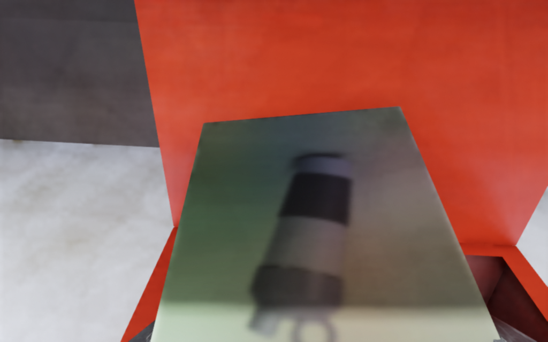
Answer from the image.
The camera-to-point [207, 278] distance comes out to nine centimetres.
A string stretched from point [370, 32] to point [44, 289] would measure thirty-five centimetres.
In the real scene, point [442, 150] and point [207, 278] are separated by sixteen centimetres, point to point.
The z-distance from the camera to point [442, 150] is twenty centimetres.
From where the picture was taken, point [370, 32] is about sixteen centimetres away.
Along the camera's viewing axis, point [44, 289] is thirty-three centimetres out.
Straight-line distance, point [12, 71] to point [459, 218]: sixty-two centimetres.
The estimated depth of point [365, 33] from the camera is sixteen centimetres.
